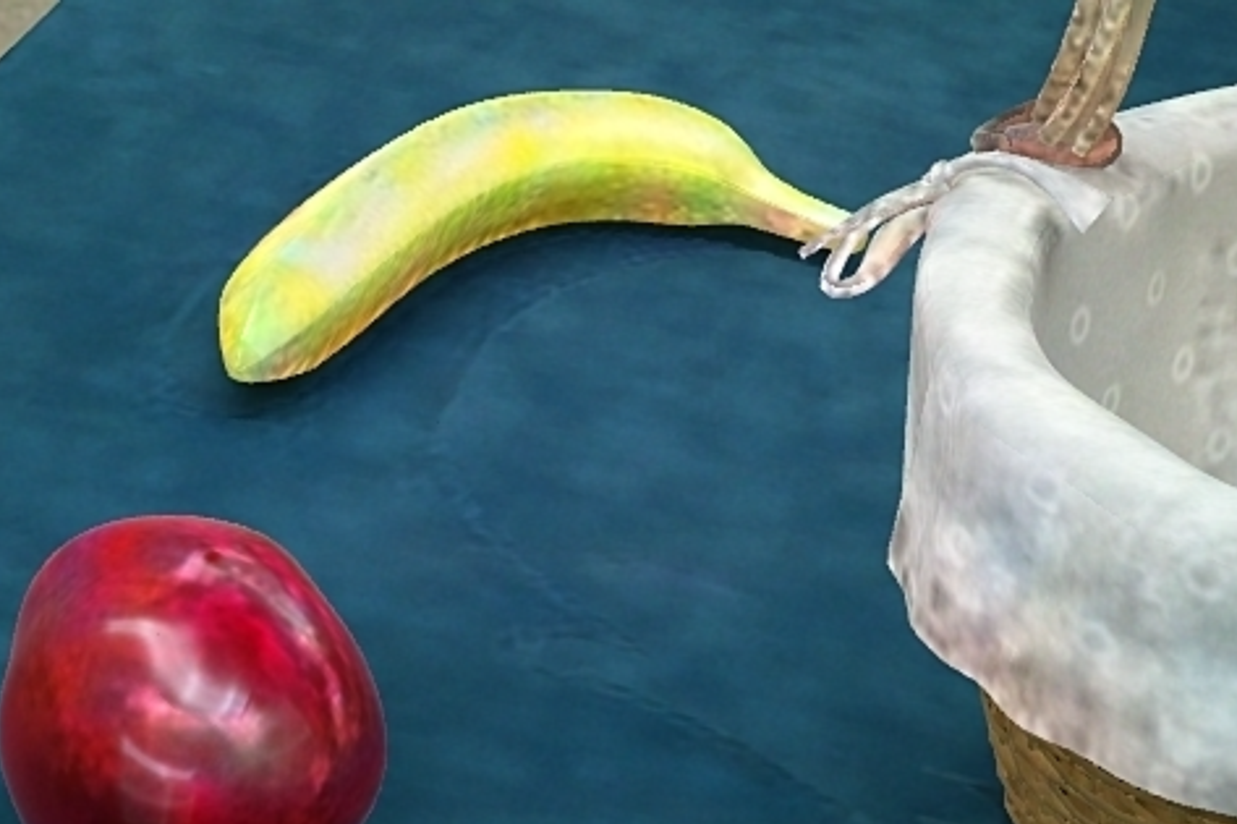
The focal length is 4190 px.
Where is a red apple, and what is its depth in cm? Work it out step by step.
Position in the image: (202, 754)
Edge pixels: (13, 800), (350, 631)
Size in the image = √((350 - 13)² + (800 - 631)²) = 377 px
Physical size ≈ 7.5 cm
Depth = focal length × physical size / size in the image = 4190 × 7.5 / 377 = 83.4 cm
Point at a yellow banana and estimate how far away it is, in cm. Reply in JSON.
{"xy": [699, 181], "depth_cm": 113.0}
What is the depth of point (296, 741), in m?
0.82
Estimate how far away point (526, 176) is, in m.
1.11
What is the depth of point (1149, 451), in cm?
73.2
